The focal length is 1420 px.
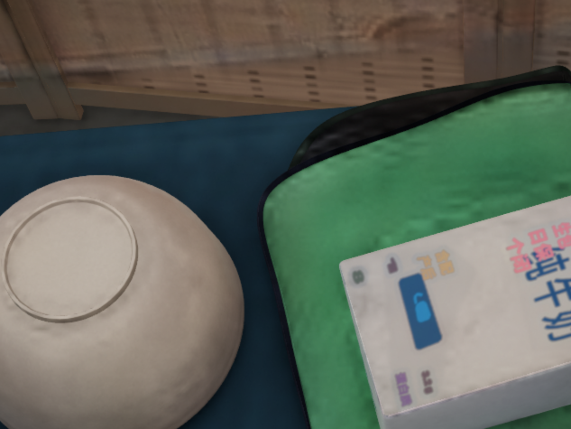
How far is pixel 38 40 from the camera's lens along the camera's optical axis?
148.1 cm

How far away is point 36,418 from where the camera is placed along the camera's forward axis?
54.6 cm

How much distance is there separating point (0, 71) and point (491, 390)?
1.14 meters

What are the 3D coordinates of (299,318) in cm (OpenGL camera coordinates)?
(0.6, -4.1, -56.3)

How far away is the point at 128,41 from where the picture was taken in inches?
57.71

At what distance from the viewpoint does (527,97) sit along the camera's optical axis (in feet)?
1.97

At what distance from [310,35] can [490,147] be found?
82.6 cm

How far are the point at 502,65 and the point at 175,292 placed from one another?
888 mm

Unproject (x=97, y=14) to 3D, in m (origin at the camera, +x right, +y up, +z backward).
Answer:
(-0.190, 0.202, -1.436)

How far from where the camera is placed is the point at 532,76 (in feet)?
2.01

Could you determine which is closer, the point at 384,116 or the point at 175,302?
the point at 175,302

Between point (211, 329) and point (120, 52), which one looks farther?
point (120, 52)

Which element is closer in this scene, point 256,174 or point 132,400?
point 132,400

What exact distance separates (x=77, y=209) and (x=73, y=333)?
0.170 feet

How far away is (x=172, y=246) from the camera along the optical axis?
1.786ft

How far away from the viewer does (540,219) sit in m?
0.53

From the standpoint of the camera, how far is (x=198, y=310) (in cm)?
54.5
